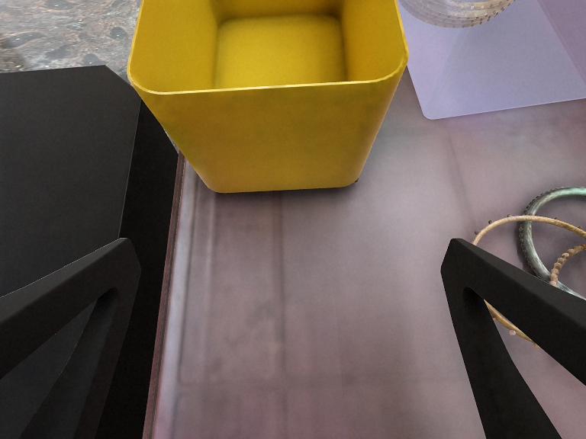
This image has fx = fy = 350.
Operator: Is the surface at [308, 193] nearer than 9.6 inches to the camera or not?
(A) Yes
(B) No
Robot: A
Operator: From this vantage point, how far off is the surface at [104, 49]?
(A) 18.0 inches
(B) 33.4 inches
Robot: B
Operator: what depth is the thin gold bangle located at [520, 218] at
(A) 3.8 inches
(B) 5.7 inches
Robot: B
Operator: how far away is the beaded copper bangle located at [558, 269] from the camera in this shot
(A) 24.2 inches
(B) 11.4 inches
(C) 51.7 inches
(D) 5.3 inches
Robot: D
